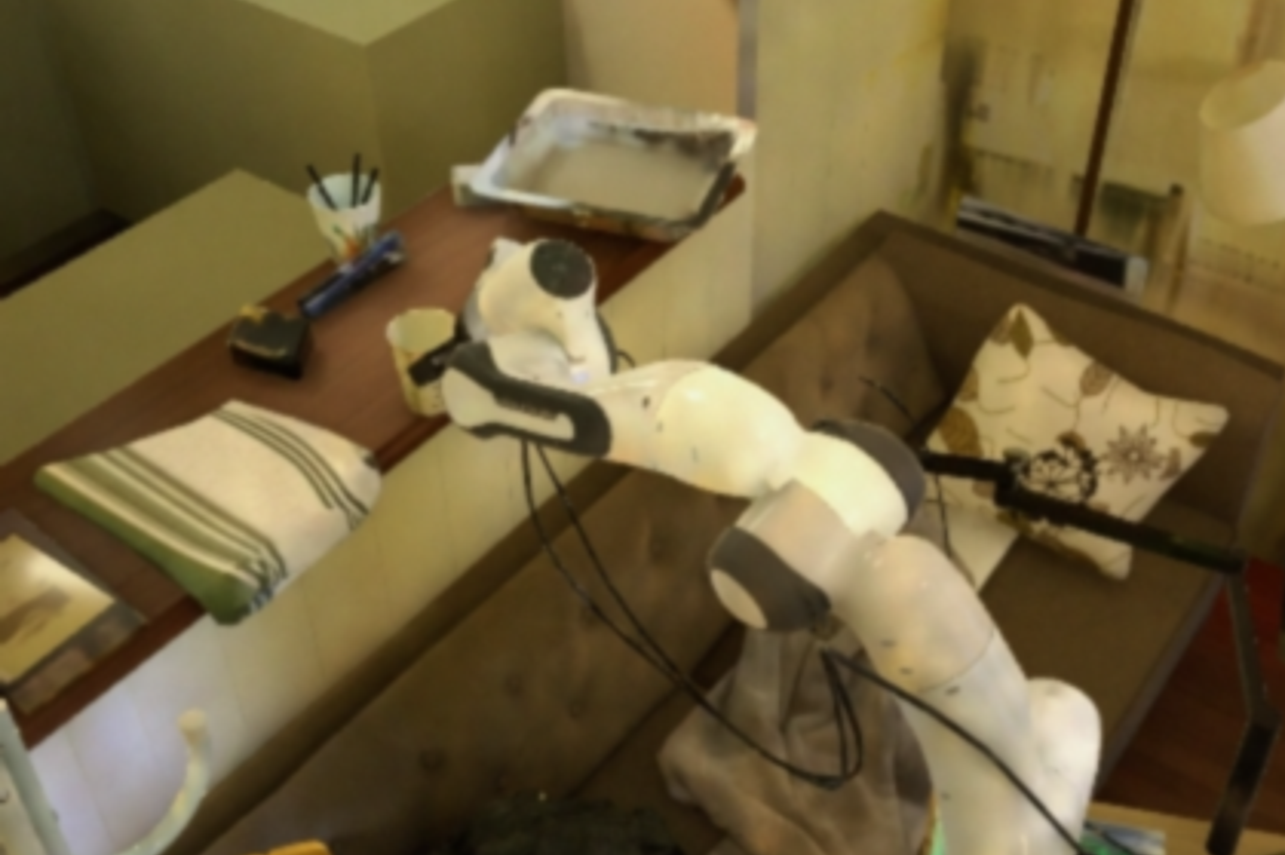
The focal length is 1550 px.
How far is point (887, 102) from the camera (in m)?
2.89
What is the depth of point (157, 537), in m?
1.73
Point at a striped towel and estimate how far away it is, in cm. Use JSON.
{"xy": [289, 488], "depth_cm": 179.7}
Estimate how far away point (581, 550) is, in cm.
228.1
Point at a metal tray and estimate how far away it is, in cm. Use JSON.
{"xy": [602, 160], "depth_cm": 239.2}
